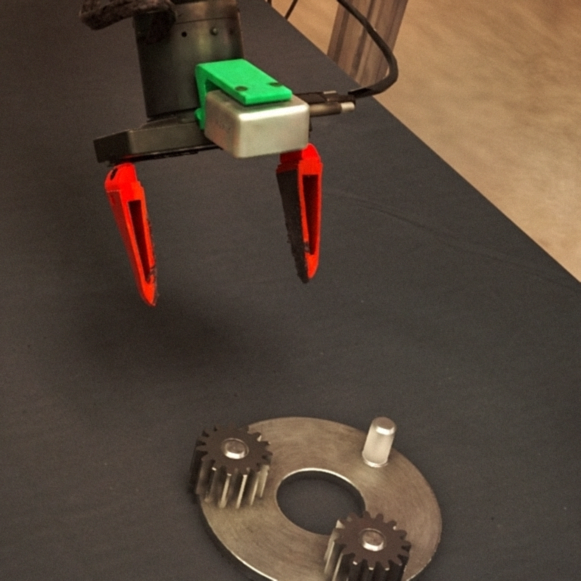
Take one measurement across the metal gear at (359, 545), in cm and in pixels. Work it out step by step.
Real size ≈ 4.4 cm
Edge pixels: (328, 545), (411, 545)
Size in pixels = 411 - 328 = 83 px
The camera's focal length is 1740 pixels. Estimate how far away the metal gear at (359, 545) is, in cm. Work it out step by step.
Depth = focal length · real size / size in pixels = 1740 · 4.4 / 83 = 92.2 cm
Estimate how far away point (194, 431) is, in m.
1.00
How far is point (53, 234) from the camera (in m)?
1.12
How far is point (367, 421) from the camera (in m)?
1.03
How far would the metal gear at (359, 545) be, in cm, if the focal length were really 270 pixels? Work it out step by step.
Depth = focal length · real size / size in pixels = 270 · 4.4 / 83 = 14.3 cm
